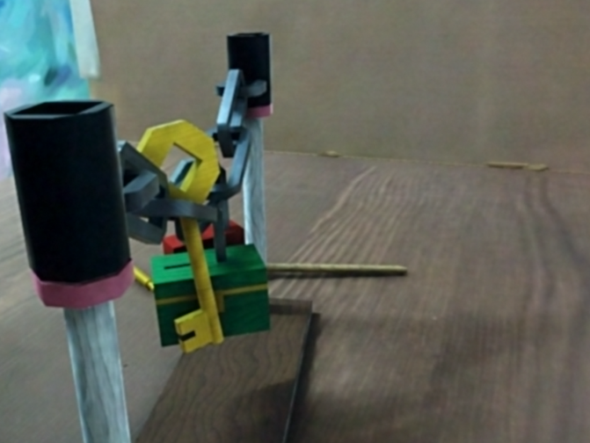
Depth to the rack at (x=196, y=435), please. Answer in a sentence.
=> The camera is 12.6 inches from the rack at (x=196, y=435).
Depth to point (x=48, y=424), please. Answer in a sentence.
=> The camera is 13.5 inches from point (x=48, y=424).
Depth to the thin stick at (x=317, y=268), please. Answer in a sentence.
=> The camera is 20.3 inches from the thin stick at (x=317, y=268).
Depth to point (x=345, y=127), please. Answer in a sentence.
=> The camera is 33.8 inches from point (x=345, y=127).
